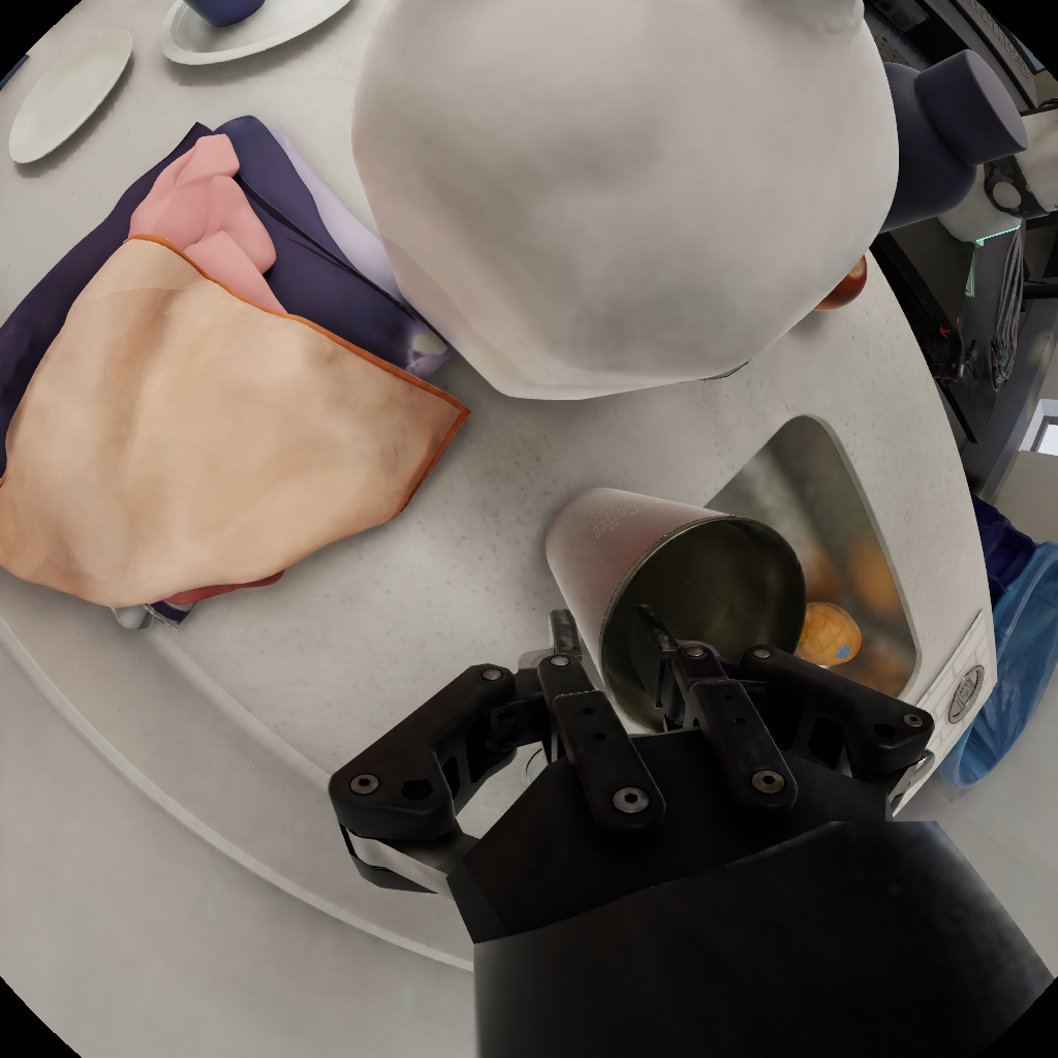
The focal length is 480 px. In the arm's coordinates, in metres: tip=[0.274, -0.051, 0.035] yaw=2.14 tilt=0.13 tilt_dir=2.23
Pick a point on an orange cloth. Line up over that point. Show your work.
Orange cloth: at (161, 394)
Where the gripper would land: (594, 623)
Offset right in the picture ≈ -0.189 m
Offset up in the picture ≈ 0.101 m
Picture right, in the arm's axes = (cos(yaw), sin(yaw)) = (cos(2.14), sin(2.14)) = (-0.539, 0.842)
Picture up, in the arm's axes = (-sin(yaw), cos(yaw)) = (-0.842, -0.539)
Move = offset right * picture right + offset up * picture up = -0.189 * (-0.539, 0.842) + 0.101 * (-0.842, -0.539) = (0.017, -0.214) m
Target = tip + move = (0.274, -0.051) + (0.017, -0.214) = (0.291, -0.265) m
Length of the move = sqrt(0.017^2 + (-0.214)^2) = 0.215 m
Lined up before the move (within 0.02 m)? 0.215 >= 0.02, so no
